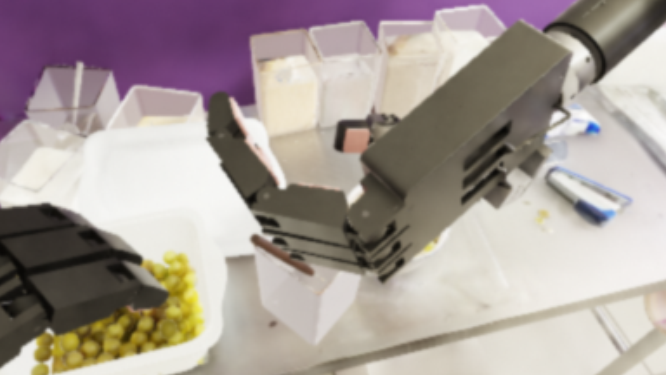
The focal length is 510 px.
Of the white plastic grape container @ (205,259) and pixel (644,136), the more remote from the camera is pixel (644,136).
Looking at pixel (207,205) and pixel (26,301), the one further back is pixel (207,205).
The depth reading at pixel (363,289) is 65.6 cm.
